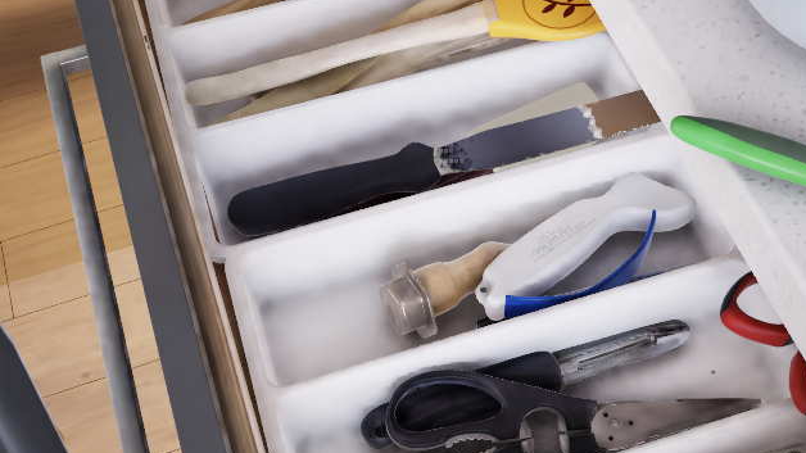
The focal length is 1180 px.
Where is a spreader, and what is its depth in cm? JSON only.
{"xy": [551, 130], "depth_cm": 71.6}
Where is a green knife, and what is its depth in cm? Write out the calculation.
Pixel: (750, 140)
Edges: (785, 179), (796, 141)
Size in the image = √((796 - 785)² + (179 - 141)²) = 40 px
Physical size ≈ 1.9 cm
Distance = focal length · physical size / size in the image = 1180 · 1.9 / 40 = 56.0 cm
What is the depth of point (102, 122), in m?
1.786
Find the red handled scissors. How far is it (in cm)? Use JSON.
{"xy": [739, 327], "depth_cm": 60.0}
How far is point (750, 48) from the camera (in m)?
0.591
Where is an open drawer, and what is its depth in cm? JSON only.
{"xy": [163, 240], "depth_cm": 58.9}
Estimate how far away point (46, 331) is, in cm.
157.7
